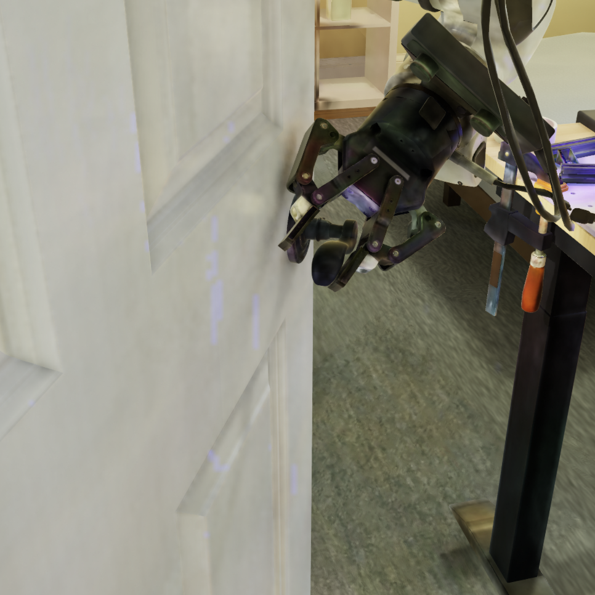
Would you say the point at x=560, y=470 or the point at x=267, y=435 is farther from the camera? the point at x=560, y=470
Check whether the distance from the camera to the point at x=412, y=298 exceeds 20 ft. Write 1 for yes and 0 for no. 0
What's the z-distance of the point at x=323, y=525 from the camera, in feet? 5.5 ft
Does the camera see the point at x=0, y=398 from a shorter distance than the point at x=547, y=493? Write 1 for yes and 0 for no. 1
Tell me how far into the scene the point at x=453, y=369 sits, measured from the camera. (in feet) 7.0 ft
